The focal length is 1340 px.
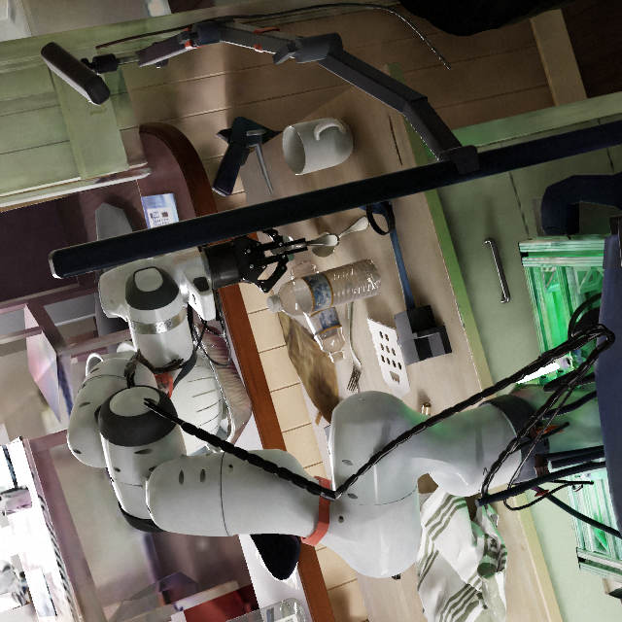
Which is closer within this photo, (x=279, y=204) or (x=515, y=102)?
(x=279, y=204)

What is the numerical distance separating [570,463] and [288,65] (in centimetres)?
135.1

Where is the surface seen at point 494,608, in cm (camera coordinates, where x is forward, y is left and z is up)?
(208.2, -28.4, -46.2)

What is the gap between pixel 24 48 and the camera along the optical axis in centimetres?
255.7

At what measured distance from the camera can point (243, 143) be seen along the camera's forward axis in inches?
99.61

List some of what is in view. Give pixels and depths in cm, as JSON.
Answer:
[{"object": "metal fork", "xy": [358, 368], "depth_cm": 241.2}, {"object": "dark clamp", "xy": [238, 137], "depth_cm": 252.7}, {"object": "clear plastic water bottle", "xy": [295, 299], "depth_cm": 218.7}, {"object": "white cup", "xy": [321, 146], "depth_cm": 218.6}, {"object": "black block", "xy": [413, 328], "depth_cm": 212.2}]

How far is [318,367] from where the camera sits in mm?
2559

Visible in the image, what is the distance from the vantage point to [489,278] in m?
2.139

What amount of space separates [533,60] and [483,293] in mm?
1106

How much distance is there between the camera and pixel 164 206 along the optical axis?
261.5cm

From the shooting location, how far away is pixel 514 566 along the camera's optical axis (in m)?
2.112

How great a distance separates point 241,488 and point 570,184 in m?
0.603

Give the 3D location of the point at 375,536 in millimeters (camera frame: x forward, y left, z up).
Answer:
(1719, -83, -289)

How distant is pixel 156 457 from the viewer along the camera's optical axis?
179.2 centimetres

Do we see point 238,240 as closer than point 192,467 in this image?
No

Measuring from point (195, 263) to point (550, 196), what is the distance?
0.647m

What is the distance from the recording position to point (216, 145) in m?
2.714

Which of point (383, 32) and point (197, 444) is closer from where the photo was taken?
point (197, 444)
